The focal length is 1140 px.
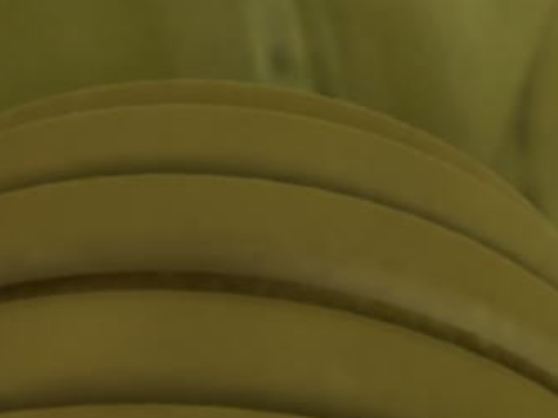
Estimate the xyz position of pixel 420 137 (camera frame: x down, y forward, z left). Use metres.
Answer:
(-0.006, 0.089, -0.011)

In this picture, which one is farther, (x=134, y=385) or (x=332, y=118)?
(x=332, y=118)

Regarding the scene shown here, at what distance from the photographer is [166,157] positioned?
0.237 ft

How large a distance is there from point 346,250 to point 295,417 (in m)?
0.013

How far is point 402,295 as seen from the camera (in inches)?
2.59

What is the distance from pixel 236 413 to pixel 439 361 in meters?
0.014

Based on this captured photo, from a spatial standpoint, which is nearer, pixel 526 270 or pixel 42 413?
pixel 42 413

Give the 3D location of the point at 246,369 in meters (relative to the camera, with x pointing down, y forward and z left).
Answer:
(0.008, 0.059, 0.002)

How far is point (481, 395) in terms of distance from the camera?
0.207 ft

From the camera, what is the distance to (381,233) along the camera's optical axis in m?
0.069

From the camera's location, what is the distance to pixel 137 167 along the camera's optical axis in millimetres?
72

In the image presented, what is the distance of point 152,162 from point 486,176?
0.031m

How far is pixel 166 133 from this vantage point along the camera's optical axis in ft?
0.244

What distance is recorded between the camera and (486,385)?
0.064 m

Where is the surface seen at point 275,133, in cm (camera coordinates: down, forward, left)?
(-0.5, 7.6, 0.0)

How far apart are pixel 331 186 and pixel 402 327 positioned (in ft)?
0.038

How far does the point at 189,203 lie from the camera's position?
6.7 centimetres

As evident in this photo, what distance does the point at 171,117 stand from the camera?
7.6 centimetres

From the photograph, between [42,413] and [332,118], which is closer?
[42,413]

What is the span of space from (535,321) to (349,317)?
0.041 ft
